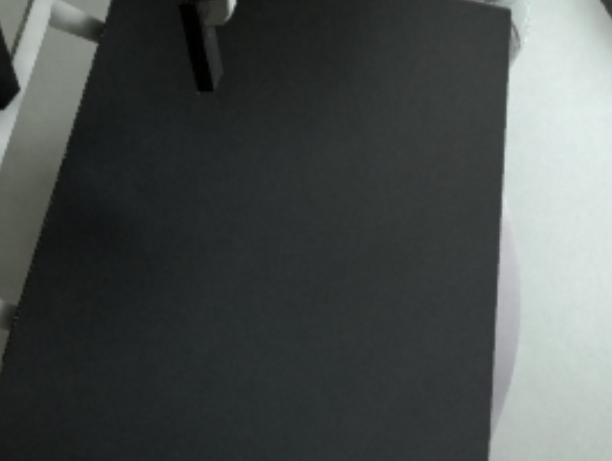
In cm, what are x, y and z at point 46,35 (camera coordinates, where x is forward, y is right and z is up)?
(70.7, -18.5, 13.9)

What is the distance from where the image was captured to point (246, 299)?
0.419 m

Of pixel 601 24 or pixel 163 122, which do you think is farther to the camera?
pixel 601 24

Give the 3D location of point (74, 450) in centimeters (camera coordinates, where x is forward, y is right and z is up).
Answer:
(37.7, -8.8, -8.4)

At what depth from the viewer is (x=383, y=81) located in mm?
484

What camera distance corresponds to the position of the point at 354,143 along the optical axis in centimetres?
46.4

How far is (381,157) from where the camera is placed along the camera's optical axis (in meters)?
0.464

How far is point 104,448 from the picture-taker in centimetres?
38.0

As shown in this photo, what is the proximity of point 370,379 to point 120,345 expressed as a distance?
0.103 m

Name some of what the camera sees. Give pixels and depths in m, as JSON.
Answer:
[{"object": "toaster oven", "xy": [303, 253], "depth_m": 0.433}]

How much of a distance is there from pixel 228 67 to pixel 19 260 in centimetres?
23.2

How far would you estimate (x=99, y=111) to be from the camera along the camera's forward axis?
44.8cm

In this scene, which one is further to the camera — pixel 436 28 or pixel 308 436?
pixel 436 28

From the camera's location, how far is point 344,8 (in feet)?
1.643

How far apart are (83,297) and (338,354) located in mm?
108

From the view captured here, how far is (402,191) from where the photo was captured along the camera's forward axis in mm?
457

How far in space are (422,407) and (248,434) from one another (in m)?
0.073

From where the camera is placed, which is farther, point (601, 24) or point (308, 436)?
point (601, 24)
